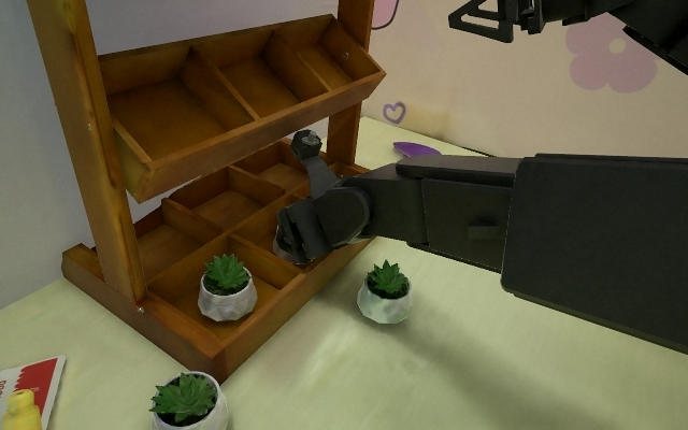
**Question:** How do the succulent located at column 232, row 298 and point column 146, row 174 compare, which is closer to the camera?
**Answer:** Point column 146, row 174

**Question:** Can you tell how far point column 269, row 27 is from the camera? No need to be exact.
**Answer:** 55 centimeters

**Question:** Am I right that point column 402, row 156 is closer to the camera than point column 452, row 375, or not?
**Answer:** No

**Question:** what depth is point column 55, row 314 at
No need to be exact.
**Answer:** 50 centimeters

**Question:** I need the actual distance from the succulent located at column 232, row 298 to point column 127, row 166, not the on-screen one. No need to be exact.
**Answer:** 18 centimeters

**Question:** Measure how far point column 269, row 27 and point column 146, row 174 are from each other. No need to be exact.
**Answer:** 28 centimeters

